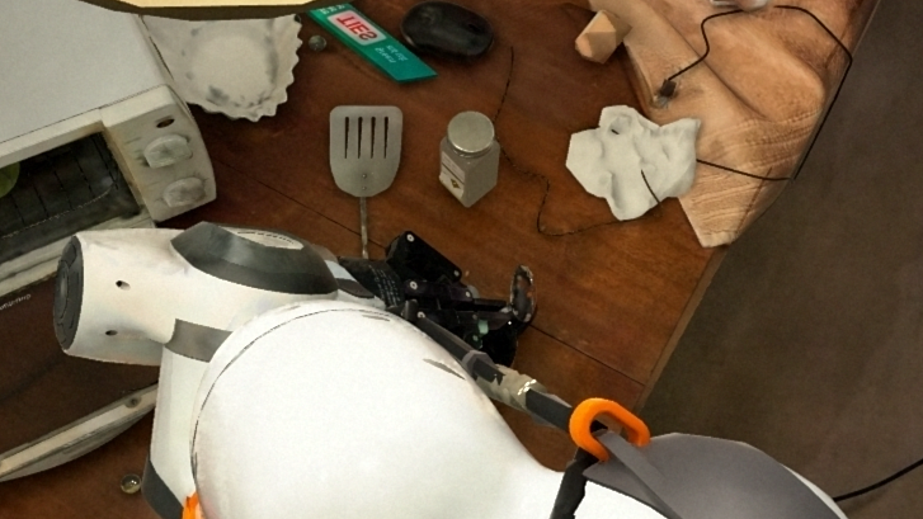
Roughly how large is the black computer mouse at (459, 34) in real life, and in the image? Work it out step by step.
Real size ≈ 9.6 cm
Edge pixels: (403, 15), (492, 45)
Size in pixels = √((492 − 403)² + (45 − 15)²) = 94 px
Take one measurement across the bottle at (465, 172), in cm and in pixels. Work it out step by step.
Real size ≈ 5.5 cm
Edge pixels: (440, 171), (497, 174)
Size in pixels = √((497 − 440)² + (174 − 171)²) = 57 px
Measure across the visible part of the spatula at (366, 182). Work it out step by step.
Real size ≈ 5.5 cm
Edge pixels: (335, 182), (392, 182)
Size in pixels = 392 − 335 = 57 px
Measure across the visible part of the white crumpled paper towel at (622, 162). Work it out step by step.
Real size ≈ 12.9 cm
Edge pixels: (568, 152), (694, 176)
Size in pixels = √((694 − 568)² + (176 − 152)²) = 128 px
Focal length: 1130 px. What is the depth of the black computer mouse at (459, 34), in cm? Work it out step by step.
Depth = focal length × real size / size in pixels = 1130 × 9.6 / 94 = 115.4 cm
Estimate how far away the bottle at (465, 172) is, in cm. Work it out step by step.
Depth = focal length × real size / size in pixels = 1130 × 5.5 / 57 = 109.0 cm
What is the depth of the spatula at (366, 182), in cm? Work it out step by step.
Depth = focal length × real size / size in pixels = 1130 × 5.5 / 57 = 109.0 cm
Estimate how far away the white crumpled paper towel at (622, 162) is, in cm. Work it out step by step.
Depth = focal length × real size / size in pixels = 1130 × 12.9 / 128 = 113.9 cm
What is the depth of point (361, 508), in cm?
33.3
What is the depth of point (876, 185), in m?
2.084
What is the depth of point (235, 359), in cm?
41.6
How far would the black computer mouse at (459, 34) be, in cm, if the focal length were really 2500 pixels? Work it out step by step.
Depth = focal length × real size / size in pixels = 2500 × 9.6 / 94 = 255.3 cm
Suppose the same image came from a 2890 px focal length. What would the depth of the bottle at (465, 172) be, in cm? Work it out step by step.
Depth = focal length × real size / size in pixels = 2890 × 5.5 / 57 = 278.9 cm
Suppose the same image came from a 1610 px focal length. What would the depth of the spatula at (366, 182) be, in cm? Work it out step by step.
Depth = focal length × real size / size in pixels = 1610 × 5.5 / 57 = 155.4 cm
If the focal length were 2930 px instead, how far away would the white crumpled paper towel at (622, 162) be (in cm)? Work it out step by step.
Depth = focal length × real size / size in pixels = 2930 × 12.9 / 128 = 295.3 cm
